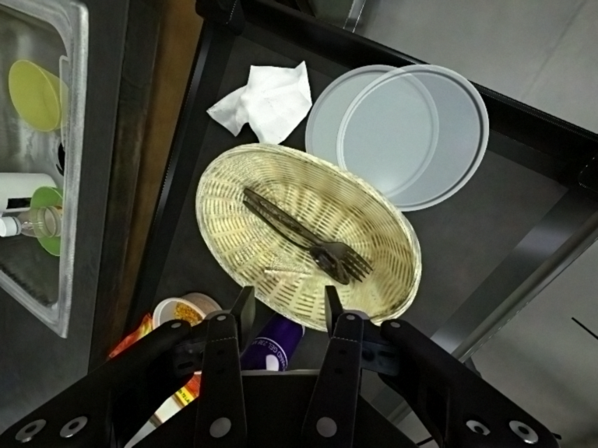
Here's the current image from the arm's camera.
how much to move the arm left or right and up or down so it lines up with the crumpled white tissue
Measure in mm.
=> Left by 28 mm and up by 149 mm
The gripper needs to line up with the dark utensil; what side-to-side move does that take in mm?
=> Right by 39 mm
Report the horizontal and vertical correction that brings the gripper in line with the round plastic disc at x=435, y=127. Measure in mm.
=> Right by 120 mm and up by 122 mm
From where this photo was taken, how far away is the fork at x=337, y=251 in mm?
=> About 266 mm
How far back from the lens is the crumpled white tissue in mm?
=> About 253 mm
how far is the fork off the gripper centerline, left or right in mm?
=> Right by 49 mm
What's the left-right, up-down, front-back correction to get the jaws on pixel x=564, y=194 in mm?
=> Right by 225 mm, up by 67 mm and forward by 50 mm
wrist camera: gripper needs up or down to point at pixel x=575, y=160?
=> Up
